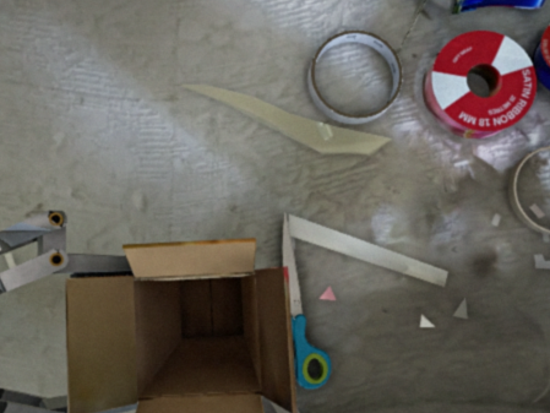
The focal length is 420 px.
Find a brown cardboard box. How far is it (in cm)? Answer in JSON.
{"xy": [205, 347], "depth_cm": 30.4}
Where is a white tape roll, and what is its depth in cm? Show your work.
Pixel: (328, 43)
Opposite edges: (321, 110), (388, 43)
Span in pixels = √((388 − 321)² + (110 − 43)²) = 95 px
Physical span ≈ 8.4 cm
Depth = focal length × physical span / span in pixels = 420 × 8.4 / 95 = 37.1 cm
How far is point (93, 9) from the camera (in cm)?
38.9
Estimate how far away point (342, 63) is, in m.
0.386
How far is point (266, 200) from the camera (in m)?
0.374
